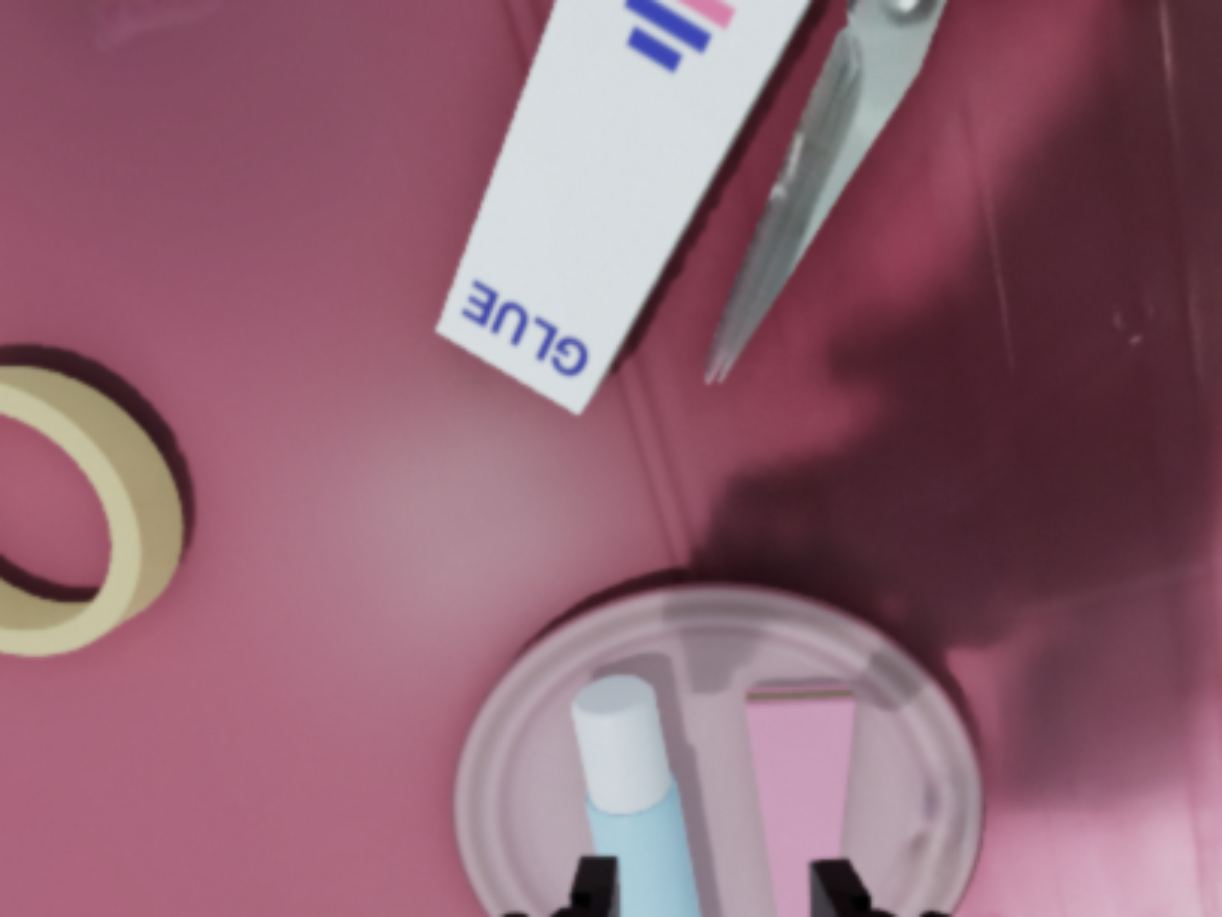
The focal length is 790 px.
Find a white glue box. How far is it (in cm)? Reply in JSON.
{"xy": [645, 143], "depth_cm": 15.7}
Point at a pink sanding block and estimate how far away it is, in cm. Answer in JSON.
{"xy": [793, 824], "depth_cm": 22.8}
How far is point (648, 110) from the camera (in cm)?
15.5
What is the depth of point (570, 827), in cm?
24.4
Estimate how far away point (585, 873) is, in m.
0.161
